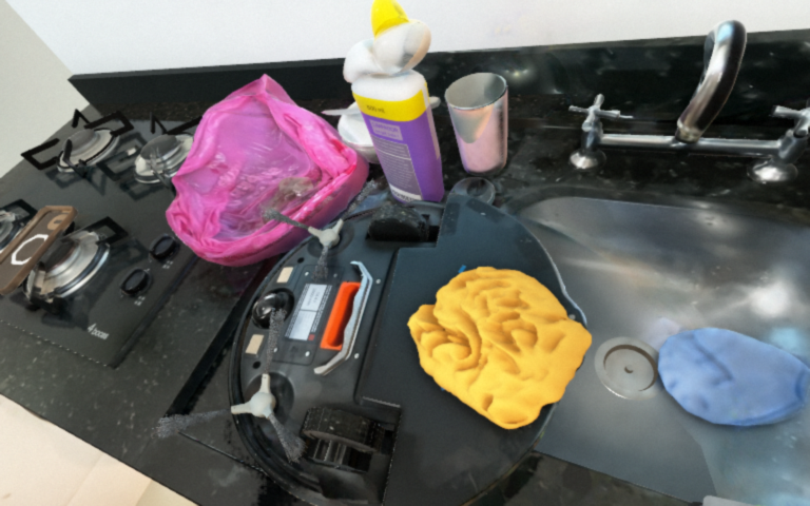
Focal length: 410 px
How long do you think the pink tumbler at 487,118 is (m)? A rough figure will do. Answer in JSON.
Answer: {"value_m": 0.13}
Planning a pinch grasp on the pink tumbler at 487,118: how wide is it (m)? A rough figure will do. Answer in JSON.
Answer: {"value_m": 0.07}
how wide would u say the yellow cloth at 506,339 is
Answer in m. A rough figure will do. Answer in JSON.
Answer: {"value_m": 0.13}
